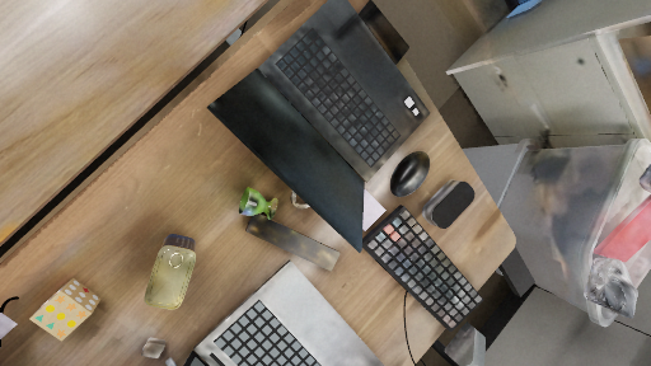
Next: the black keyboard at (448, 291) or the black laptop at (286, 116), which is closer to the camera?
the black laptop
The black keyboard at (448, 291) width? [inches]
4.7 inches
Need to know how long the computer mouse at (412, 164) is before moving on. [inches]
4.3 inches
